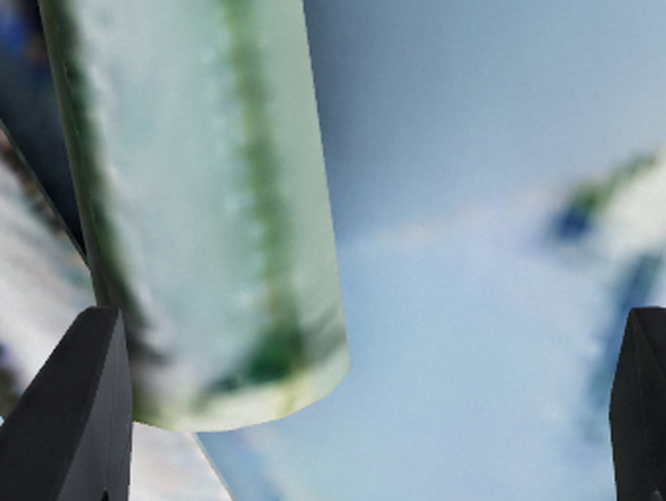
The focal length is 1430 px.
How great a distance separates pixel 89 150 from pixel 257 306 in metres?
0.026

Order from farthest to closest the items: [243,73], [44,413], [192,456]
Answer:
1. [192,456]
2. [243,73]
3. [44,413]

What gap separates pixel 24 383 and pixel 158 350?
0.124ft

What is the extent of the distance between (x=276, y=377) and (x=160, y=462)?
0.132ft

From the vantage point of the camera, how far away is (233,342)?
0.165m

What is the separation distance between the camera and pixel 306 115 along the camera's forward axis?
0.541 feet

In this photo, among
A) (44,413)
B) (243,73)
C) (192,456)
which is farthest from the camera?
(192,456)

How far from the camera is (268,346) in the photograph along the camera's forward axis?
0.545ft

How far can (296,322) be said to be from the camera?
168 mm

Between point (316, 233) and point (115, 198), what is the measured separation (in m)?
0.024

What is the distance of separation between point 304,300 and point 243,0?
36mm

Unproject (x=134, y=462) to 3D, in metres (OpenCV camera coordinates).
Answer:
(-0.028, 0.029, 0.201)

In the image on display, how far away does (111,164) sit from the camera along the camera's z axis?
6.28 inches

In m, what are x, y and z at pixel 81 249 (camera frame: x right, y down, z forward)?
(-0.034, 0.000, 0.191)

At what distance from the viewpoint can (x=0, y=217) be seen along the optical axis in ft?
0.615

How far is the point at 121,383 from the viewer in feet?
0.391

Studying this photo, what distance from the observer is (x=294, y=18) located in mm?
161

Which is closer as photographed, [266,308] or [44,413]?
[44,413]

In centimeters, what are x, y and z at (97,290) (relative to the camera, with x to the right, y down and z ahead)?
(-2.8, 0.5, 17.3)

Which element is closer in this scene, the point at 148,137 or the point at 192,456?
the point at 148,137

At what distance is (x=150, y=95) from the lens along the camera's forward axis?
0.154m
